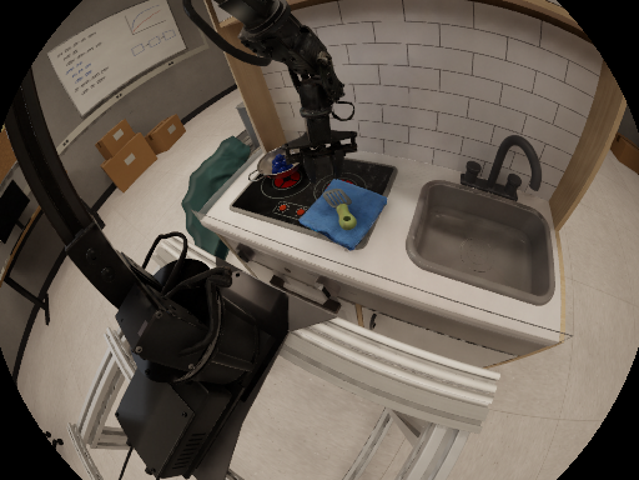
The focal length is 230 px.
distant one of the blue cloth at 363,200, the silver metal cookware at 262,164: The silver metal cookware.
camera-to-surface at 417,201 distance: 34.4 cm.
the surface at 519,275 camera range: 28.0 cm.
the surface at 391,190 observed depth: 36.9 cm.
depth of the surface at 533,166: 19.7 cm.
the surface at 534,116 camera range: 20.5 cm.
